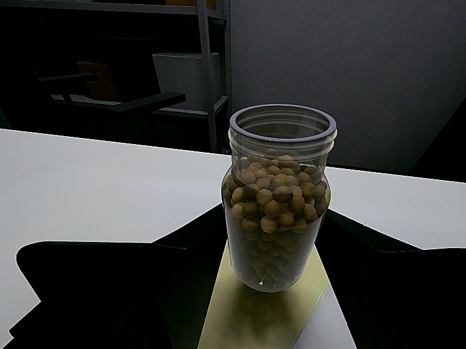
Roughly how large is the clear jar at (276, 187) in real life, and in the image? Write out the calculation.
Real size ≈ 9.0 cm
Endpoints: (265, 291), (285, 104)
Size in the image = √((285 - 265)² + (291 - 104)²) = 188 px
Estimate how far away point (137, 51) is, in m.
0.90
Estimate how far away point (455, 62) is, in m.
1.01
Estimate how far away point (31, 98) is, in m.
0.47
